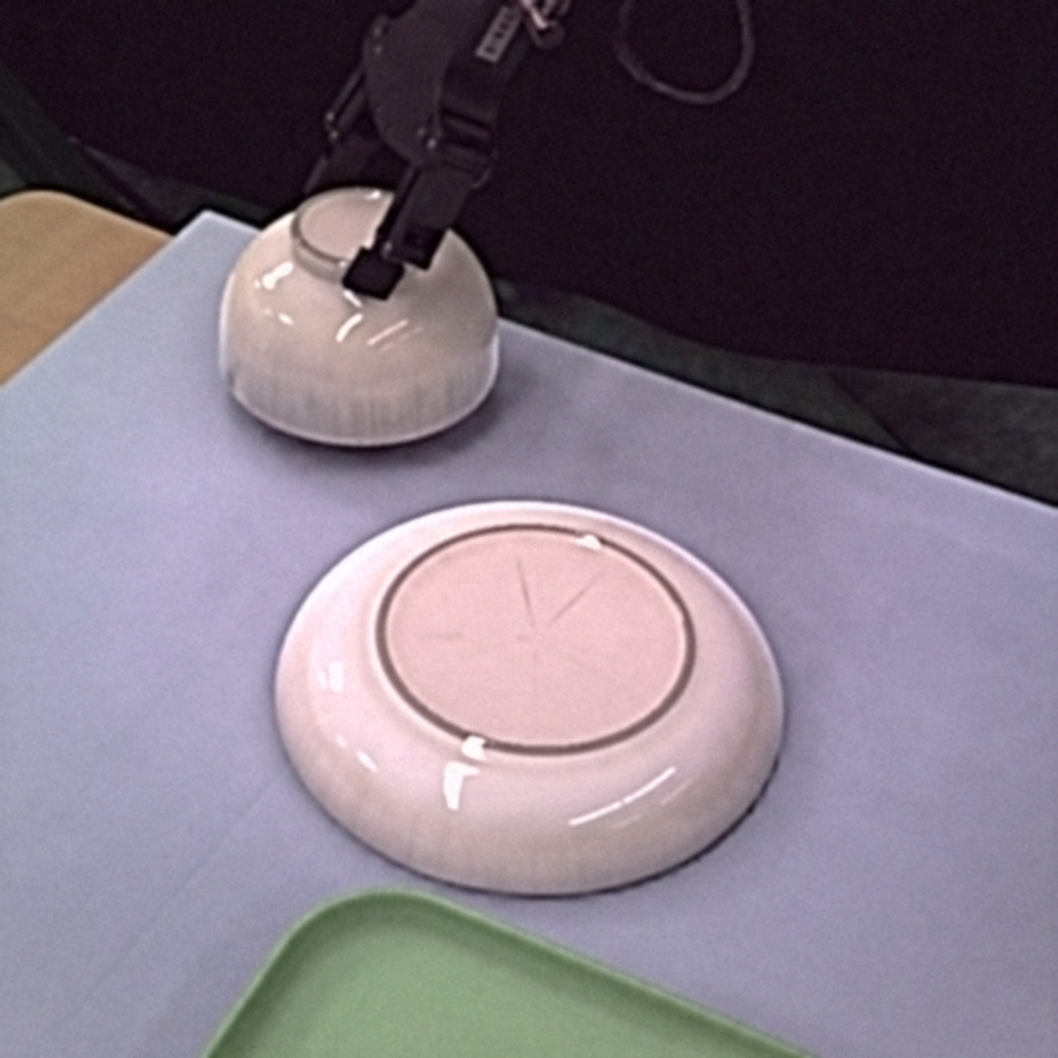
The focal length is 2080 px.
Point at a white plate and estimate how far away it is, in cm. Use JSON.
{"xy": [562, 731], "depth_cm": 68.8}
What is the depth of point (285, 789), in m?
0.702
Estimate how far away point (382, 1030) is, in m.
0.576
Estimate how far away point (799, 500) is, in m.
0.824
